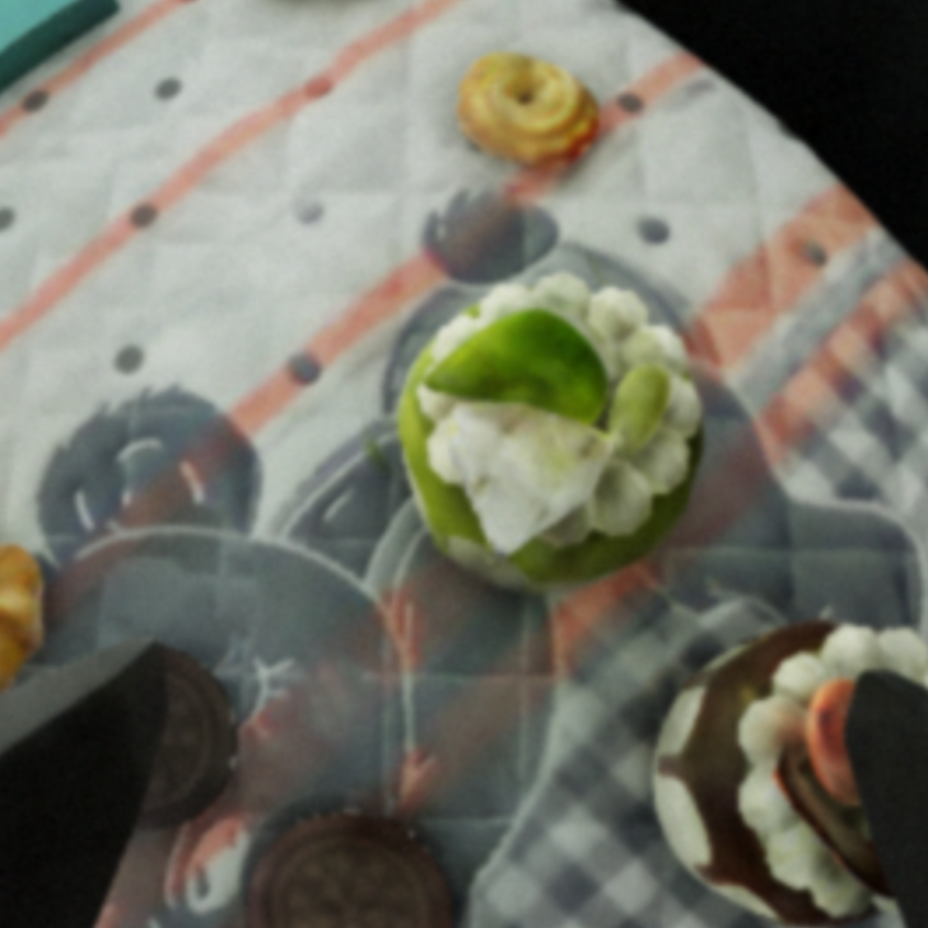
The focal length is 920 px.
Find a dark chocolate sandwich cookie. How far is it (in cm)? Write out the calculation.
Pixel: (327, 894)
Opposite edges: (248, 910), (450, 910)
Size in the image = 450 - 248 = 202 px
True size ~ 4.7 cm
Depth = focal length * true size / size in the image = 920 * 4.7 / 202 = 21.4 cm
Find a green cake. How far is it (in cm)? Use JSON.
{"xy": [548, 464], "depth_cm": 17.0}
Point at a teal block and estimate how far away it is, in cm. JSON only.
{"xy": [40, 15], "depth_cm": 23.0}
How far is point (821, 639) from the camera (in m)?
0.18
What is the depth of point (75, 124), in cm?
24.1
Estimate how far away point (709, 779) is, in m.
0.18
